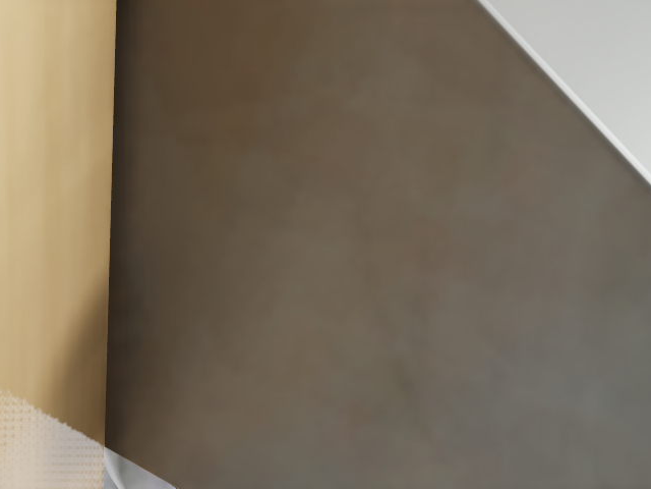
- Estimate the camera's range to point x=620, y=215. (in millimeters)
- 493 mm
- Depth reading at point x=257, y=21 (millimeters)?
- 515 mm
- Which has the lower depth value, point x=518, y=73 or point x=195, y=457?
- point x=518, y=73
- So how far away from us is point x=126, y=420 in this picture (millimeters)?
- 642 mm
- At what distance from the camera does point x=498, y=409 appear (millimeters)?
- 555 mm
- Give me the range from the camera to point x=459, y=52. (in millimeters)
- 488 mm
